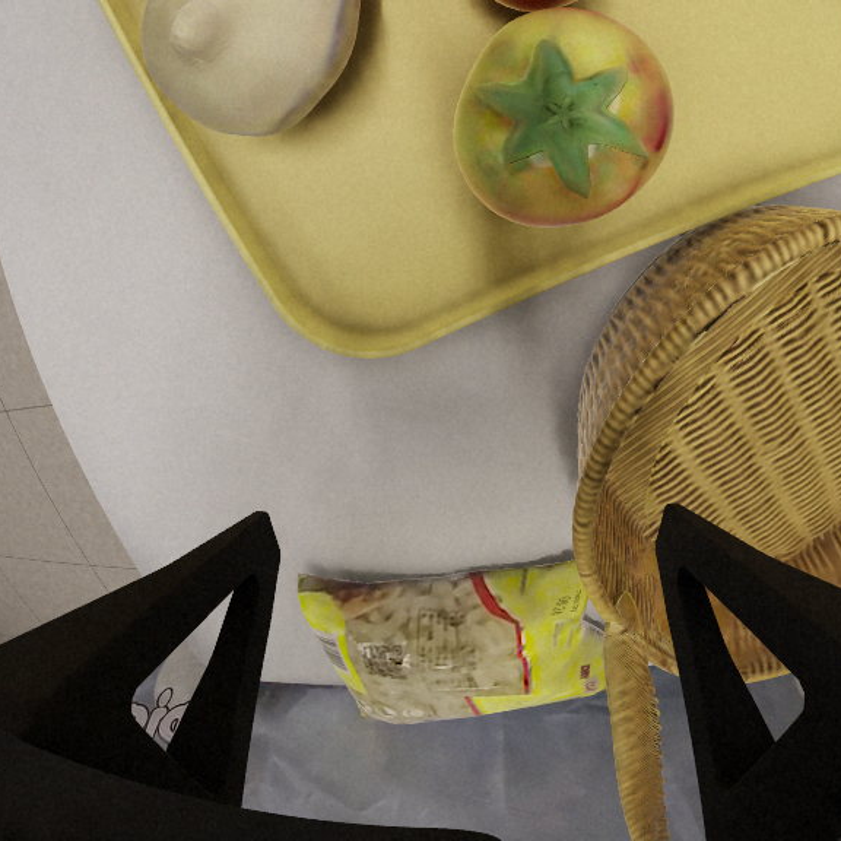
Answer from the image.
I need to know whether the food bag at pixel [507, 637] is less than 8 centimetres from the hand's fingertips. Write 1 for yes and 0 for no.
0

If I wanted my jaws lined up with pixel [288, 224], how far would I slide sideways? In cm, please.
Maybe 7.2 centimetres to the left.

How much further along its pointing direction must the tool tip go to reach the level of pixel [373, 649]? In cm, please.
That'd be 8.6 centimetres.

